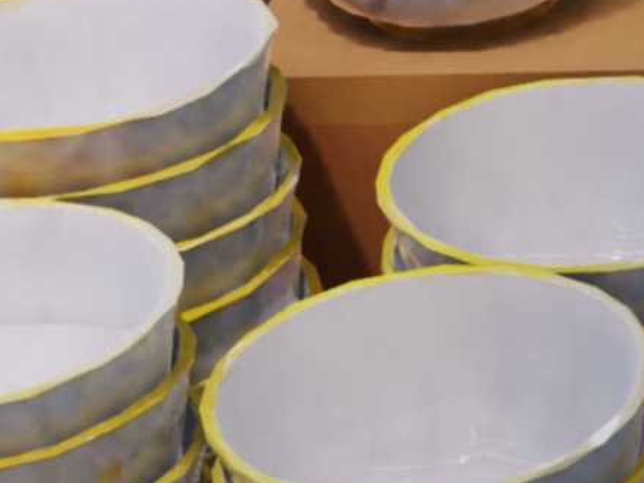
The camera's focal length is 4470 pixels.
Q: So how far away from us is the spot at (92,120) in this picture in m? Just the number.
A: 1.35
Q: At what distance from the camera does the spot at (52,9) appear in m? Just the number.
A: 1.35
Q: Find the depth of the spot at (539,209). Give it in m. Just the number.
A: 1.33
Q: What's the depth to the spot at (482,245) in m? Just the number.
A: 1.32
